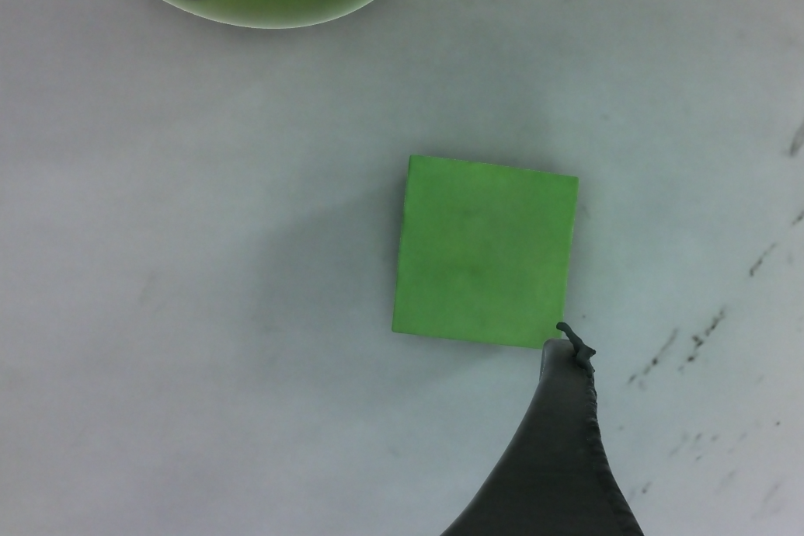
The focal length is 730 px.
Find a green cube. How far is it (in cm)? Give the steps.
Position in the image: (503, 261)
Edges: (474, 341), (494, 164)
Apparent size = √((494 − 474)² + (341 − 164)²) = 178 px
True size ≈ 3.5 cm
Distance = focal length × true size / apparent size = 730 × 3.5 / 178 = 14.4 cm
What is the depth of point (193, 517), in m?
0.176
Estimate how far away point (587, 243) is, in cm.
17.6
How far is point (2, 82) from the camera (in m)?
0.174
